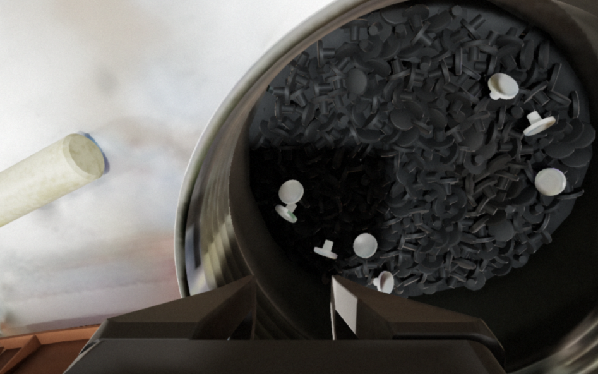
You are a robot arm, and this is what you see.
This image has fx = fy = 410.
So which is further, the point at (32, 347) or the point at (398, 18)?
the point at (32, 347)
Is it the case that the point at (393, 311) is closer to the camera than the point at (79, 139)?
yep
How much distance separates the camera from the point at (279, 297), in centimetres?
25 cm
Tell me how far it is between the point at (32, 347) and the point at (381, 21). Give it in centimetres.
43 cm
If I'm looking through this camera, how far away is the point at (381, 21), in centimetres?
22 cm
